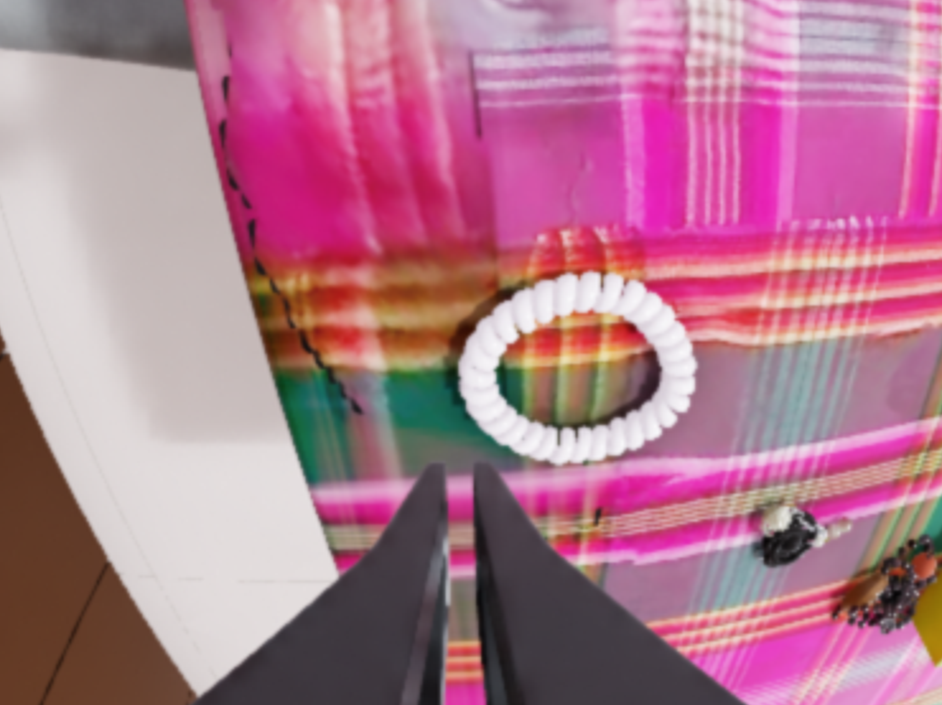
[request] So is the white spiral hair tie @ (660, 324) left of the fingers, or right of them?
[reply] Right
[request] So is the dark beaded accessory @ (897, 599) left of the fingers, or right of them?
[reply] Right
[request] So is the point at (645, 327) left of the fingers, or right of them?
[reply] Right
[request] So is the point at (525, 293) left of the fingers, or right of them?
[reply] Right
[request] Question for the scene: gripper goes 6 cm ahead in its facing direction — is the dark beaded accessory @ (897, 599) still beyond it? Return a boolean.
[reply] False
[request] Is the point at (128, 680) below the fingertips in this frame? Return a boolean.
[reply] True
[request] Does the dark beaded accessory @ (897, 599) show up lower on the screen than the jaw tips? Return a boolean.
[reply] True
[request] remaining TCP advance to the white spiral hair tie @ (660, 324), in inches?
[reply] 1.7 in
